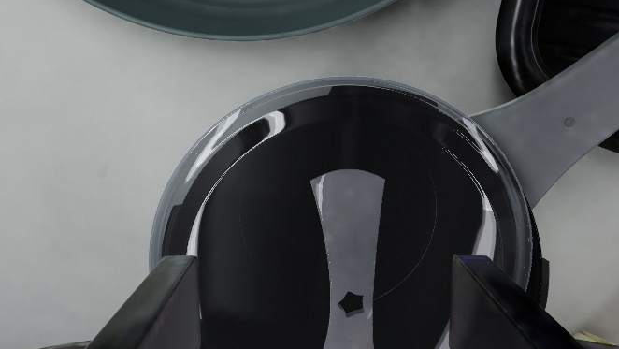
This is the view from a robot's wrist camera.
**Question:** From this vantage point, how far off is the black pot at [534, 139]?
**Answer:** About 5.0 in.

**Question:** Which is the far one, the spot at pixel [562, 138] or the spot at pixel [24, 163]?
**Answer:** The spot at pixel [24, 163].

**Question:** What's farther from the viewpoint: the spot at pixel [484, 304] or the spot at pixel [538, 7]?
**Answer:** The spot at pixel [538, 7].

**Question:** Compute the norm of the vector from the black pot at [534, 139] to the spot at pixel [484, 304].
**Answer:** About 2.9 in.

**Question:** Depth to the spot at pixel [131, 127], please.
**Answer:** About 7.9 in.

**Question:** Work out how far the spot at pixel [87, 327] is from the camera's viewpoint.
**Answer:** About 8.7 in.

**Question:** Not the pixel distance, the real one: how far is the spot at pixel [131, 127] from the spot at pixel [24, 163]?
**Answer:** About 2.2 in.

